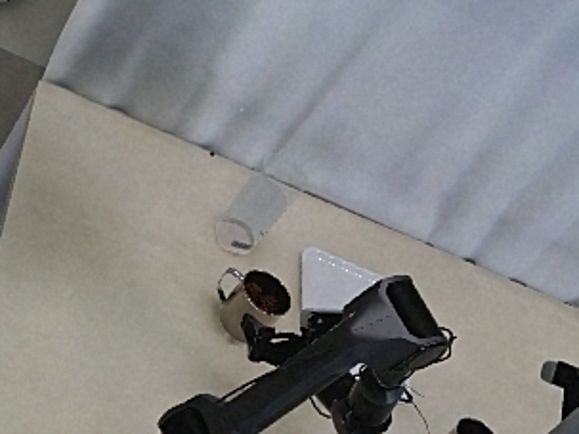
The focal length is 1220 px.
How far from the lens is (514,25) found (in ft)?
6.33

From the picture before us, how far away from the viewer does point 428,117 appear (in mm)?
2059

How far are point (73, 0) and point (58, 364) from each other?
2.623ft

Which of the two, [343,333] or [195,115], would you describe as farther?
[195,115]

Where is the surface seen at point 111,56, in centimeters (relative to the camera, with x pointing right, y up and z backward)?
(-28.8, 26.0, -195.6)

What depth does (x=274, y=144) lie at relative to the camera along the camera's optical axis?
82.40 inches

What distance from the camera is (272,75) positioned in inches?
78.57

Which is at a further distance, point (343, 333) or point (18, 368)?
point (18, 368)

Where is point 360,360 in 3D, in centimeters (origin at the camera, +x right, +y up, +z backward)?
(7.7, -15.7, -137.3)

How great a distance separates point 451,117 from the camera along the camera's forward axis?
205.9cm

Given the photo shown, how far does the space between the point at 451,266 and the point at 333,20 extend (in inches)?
22.24

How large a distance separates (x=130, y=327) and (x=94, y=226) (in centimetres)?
18.1

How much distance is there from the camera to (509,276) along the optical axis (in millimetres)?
2322

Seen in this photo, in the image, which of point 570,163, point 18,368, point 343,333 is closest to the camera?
point 343,333

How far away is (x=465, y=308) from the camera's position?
218.8 centimetres

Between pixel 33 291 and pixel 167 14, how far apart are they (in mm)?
505

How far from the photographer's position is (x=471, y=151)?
2120 mm
